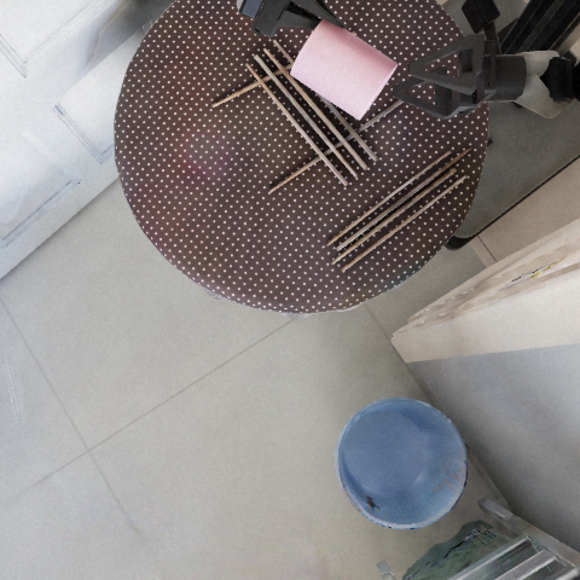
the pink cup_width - 4in
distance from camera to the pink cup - 34in
